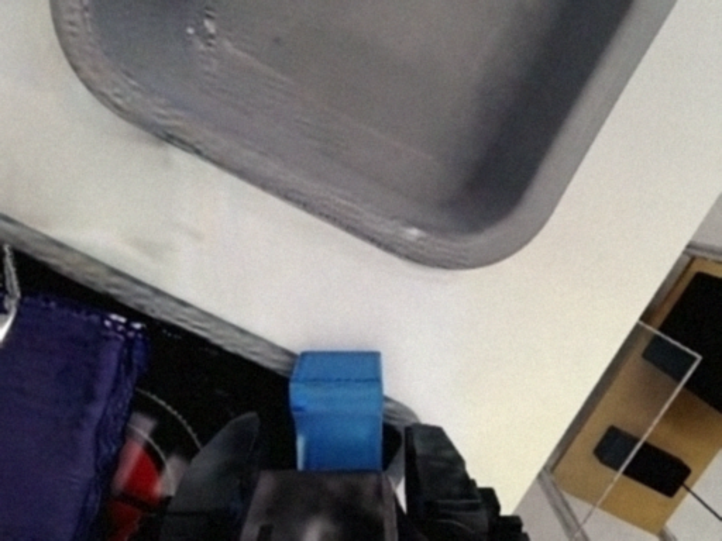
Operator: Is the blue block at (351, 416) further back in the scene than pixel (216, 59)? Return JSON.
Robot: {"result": false}
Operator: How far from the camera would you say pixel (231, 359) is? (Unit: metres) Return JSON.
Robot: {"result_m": 0.18}
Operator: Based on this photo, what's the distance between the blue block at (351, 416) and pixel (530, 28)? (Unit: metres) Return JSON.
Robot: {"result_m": 0.18}
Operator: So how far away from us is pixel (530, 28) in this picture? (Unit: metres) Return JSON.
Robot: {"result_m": 0.22}
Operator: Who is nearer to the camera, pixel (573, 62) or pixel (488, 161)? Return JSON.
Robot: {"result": "pixel (573, 62)"}
